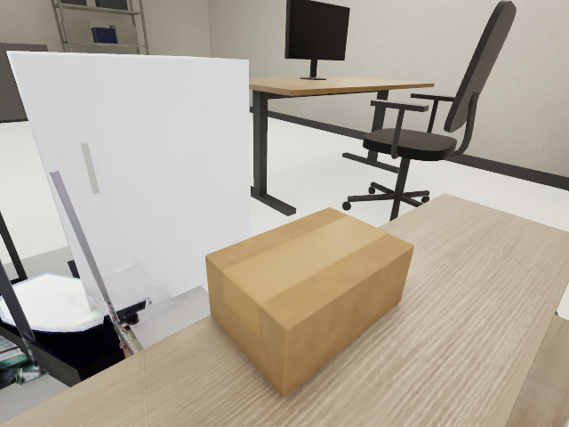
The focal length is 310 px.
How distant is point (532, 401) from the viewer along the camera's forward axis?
35.2 centimetres

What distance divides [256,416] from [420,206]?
40.4cm

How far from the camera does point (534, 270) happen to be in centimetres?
35.3

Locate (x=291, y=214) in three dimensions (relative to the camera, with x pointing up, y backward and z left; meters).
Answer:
(-0.008, -1.936, -0.041)

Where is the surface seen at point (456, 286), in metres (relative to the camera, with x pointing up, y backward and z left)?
(-0.075, -0.323, -0.176)

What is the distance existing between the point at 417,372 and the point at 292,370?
0.324 ft

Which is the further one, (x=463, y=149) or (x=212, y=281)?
(x=463, y=149)

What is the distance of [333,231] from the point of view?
0.285 m

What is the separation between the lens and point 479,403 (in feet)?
0.699

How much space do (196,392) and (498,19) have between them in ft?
5.412

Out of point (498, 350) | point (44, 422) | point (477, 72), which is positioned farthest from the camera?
point (477, 72)

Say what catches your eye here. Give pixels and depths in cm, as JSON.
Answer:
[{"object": "cardboard box", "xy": [308, 288], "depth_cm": 21.4}]

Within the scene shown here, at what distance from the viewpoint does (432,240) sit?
1.328ft

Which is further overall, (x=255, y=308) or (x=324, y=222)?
(x=324, y=222)

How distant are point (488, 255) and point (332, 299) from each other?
273mm

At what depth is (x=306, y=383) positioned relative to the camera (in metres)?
0.221

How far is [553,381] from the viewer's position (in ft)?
1.233

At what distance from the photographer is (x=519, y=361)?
24.4 cm
